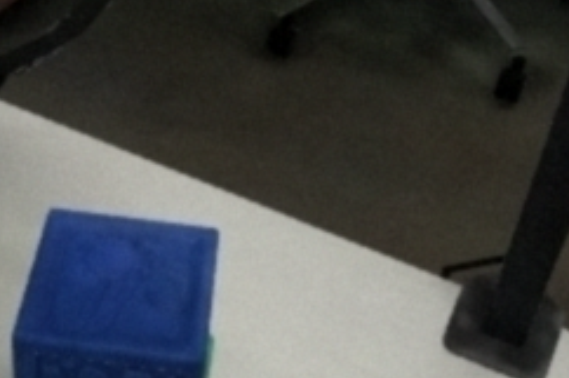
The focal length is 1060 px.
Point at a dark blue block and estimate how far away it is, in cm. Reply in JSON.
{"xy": [132, 304], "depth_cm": 30.3}
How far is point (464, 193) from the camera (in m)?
1.581
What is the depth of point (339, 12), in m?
1.962
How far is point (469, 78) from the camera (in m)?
1.818
